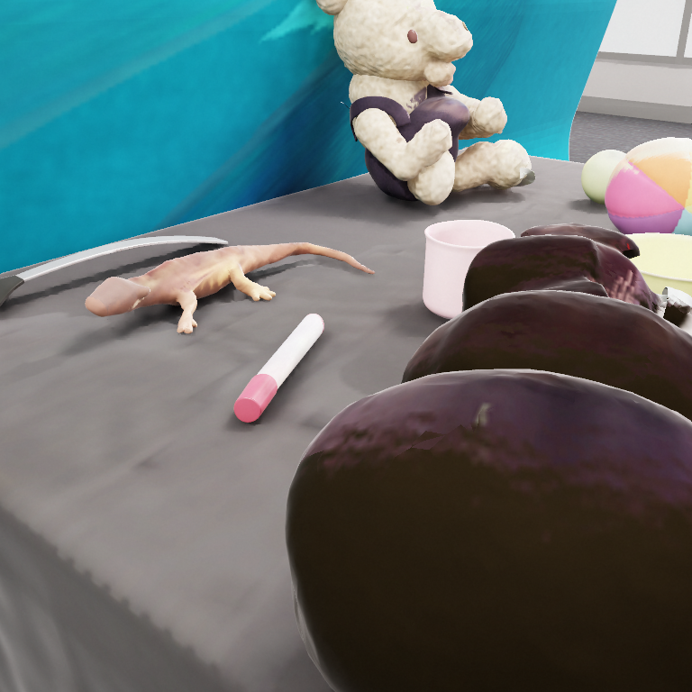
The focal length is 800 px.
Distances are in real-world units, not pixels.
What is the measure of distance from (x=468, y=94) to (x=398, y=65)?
424 millimetres

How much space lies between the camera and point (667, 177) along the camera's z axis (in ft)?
2.463

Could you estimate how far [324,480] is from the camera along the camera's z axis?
0.792ft

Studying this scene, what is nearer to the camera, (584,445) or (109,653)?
(584,445)

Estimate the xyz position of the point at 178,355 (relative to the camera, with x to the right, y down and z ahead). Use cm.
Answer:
(-11.8, 0.7, 56.6)

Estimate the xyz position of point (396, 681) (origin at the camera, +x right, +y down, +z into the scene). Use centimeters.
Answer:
(1.4, 9.2, 22.1)

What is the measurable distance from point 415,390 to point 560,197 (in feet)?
2.603

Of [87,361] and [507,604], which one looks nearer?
[507,604]

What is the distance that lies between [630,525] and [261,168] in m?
0.824

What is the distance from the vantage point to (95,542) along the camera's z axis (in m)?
0.379

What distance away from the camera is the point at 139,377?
0.535 meters

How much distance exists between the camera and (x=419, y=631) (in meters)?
0.213

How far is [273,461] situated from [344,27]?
602 mm

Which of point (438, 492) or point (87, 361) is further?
point (87, 361)

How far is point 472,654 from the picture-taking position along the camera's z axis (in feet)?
0.676

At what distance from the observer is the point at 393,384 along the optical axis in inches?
20.86

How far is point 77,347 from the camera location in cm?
57.7

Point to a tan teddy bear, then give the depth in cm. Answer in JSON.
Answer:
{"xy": [414, 70], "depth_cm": 89.2}
